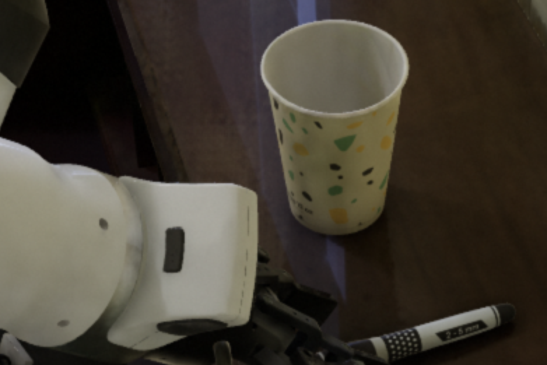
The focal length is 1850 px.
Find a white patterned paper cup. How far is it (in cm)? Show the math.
Position in the image: (353, 62)
Endpoints: (324, 21), (369, 225)
Size in pixels = √((369 - 324)² + (225 - 21)²) = 209 px
Physical size ≈ 12.9 cm
Depth = focal length · physical size / size in pixels = 1850 · 12.9 / 209 = 114.2 cm
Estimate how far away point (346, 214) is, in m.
1.138
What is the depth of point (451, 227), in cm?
115.6
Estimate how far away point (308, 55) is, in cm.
113.2
